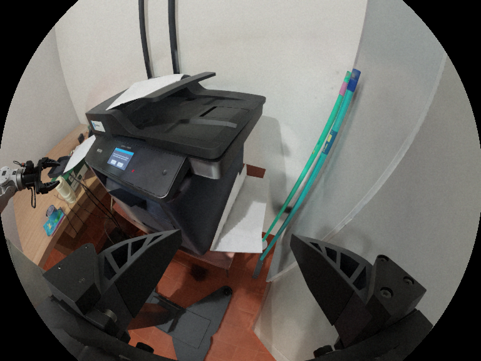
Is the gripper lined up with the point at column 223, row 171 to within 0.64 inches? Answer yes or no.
no
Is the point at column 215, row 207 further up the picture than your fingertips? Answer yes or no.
Yes.
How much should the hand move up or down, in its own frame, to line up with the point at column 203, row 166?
It's 3.9 centimeters up in the gripper's frame.
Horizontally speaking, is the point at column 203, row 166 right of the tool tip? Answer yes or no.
no
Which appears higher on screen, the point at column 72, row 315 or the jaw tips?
In the shot, the jaw tips appear higher than the point at column 72, row 315.
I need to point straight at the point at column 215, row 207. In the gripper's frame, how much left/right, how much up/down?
Shift 7.4 centimeters to the left and 10.6 centimeters down.
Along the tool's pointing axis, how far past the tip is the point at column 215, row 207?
Something like 38.9 centimeters.
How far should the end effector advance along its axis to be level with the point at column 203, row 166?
Approximately 20.1 centimeters.
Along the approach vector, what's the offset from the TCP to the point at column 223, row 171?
21.7 centimeters more.
